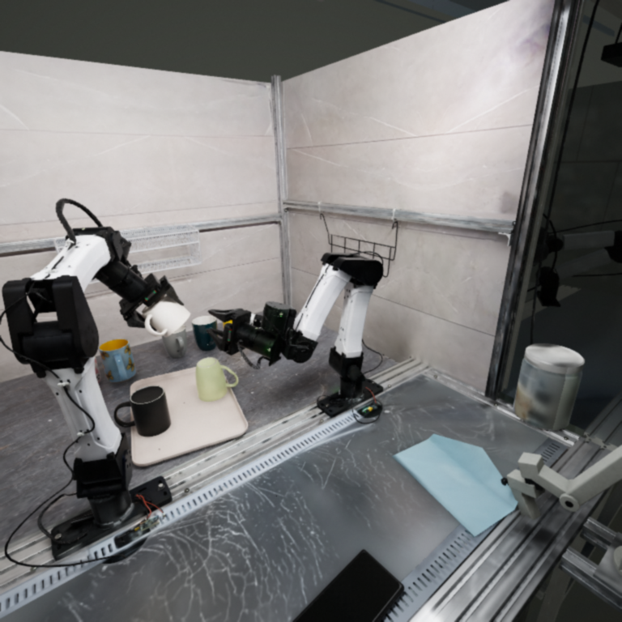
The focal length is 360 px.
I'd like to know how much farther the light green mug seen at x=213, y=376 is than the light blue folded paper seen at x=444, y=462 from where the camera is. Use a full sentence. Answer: Seen from the camera, the light green mug seen at x=213, y=376 lies further off than the light blue folded paper seen at x=444, y=462 by about 212 mm.
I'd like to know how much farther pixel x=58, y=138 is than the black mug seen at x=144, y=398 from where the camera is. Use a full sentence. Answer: Seen from the camera, pixel x=58, y=138 lies further off than the black mug seen at x=144, y=398 by about 209 mm.
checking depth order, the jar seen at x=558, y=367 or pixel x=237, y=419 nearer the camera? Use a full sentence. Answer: Out of the jar seen at x=558, y=367 and pixel x=237, y=419, closest to the camera is the jar seen at x=558, y=367.
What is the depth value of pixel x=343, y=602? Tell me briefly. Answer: In camera coordinates, pixel x=343, y=602 has a depth of 535 mm.
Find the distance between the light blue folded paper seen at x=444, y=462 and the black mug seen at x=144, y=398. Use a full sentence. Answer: The straight-line distance between the light blue folded paper seen at x=444, y=462 and the black mug seen at x=144, y=398 is 715 mm.
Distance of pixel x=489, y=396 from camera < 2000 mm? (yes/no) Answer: Yes.
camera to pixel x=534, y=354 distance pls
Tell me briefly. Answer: From the lens, pixel x=534, y=354 is about 871 mm away.
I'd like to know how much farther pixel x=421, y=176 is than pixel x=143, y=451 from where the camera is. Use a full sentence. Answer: Subtracting the depth of pixel x=143, y=451 from that of pixel x=421, y=176 gives 194 mm.
